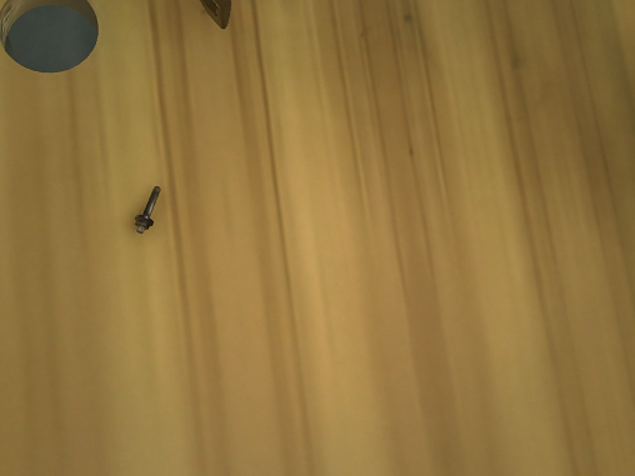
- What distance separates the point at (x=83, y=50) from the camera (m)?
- 1.170 m.
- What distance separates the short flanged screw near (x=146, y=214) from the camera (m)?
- 0.395 m.
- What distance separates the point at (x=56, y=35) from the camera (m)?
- 1.166 m.
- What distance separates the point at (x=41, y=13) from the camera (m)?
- 1.167 m.
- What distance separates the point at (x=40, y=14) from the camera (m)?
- 1.167 m.
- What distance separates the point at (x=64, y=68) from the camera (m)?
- 1.158 m.
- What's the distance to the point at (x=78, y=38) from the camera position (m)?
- 1.172 m.
